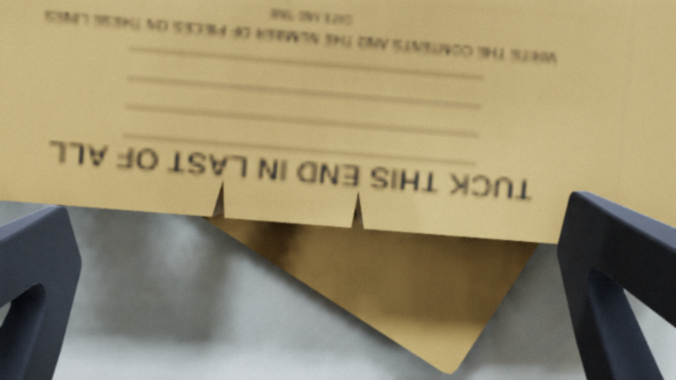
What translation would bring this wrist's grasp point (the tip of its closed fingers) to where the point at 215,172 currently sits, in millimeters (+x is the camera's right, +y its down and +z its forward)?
(-25, -11, 34)

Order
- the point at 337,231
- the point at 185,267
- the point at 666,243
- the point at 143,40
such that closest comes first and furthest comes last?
the point at 666,243 → the point at 143,40 → the point at 337,231 → the point at 185,267

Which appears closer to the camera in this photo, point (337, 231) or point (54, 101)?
point (54, 101)

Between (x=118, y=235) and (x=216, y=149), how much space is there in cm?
7.9

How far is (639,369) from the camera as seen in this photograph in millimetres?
99

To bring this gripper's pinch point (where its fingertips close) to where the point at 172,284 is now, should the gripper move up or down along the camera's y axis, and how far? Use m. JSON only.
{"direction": "down", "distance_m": 0.024}

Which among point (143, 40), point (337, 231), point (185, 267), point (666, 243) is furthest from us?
point (185, 267)

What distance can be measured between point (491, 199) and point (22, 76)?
114mm

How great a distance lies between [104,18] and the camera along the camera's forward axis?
151mm

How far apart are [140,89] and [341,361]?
113 millimetres

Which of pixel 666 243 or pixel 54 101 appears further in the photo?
pixel 54 101

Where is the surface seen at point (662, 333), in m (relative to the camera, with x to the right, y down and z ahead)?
(0.108, 0.048, 0.216)

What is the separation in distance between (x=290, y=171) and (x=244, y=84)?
0.023 m

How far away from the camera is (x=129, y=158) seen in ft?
0.499

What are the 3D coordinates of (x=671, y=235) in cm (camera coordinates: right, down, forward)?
(4.5, 0.6, 8.7)

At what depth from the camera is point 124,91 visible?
15.2 cm

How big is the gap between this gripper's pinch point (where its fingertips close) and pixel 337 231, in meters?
0.072

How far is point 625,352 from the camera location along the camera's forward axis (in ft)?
0.329

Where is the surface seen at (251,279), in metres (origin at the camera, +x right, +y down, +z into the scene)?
(-0.029, 0.030, 0.214)

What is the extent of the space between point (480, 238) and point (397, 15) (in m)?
0.073

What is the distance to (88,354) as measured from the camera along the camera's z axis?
214 millimetres

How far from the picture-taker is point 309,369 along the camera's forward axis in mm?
215

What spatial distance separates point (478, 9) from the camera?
0.152 m

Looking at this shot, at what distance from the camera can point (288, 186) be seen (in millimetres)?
153

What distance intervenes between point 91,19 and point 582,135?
4.67 inches

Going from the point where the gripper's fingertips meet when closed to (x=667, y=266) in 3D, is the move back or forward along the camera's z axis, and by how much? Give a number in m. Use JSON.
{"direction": "back", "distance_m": 0.037}
